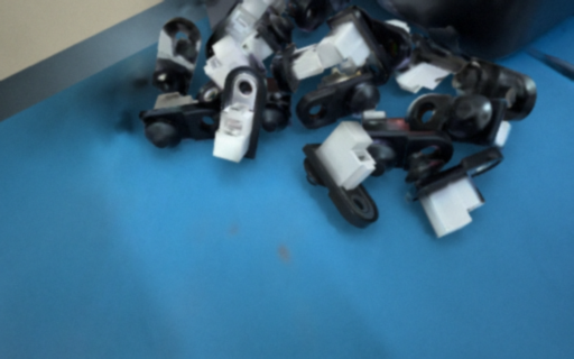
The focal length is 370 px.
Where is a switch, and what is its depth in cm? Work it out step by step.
Pixel: (342, 39)
Edge pixels: (326, 65), (376, 40)
Span in pixels = √((376 - 326)² + (65 - 40)²) = 56 px
Physical span ≈ 2.8 cm
Depth = focal length × physical span / span in pixels = 370 × 2.8 / 56 = 18.5 cm
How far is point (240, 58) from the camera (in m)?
0.195
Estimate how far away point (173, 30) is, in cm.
19.3
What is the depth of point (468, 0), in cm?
18.5
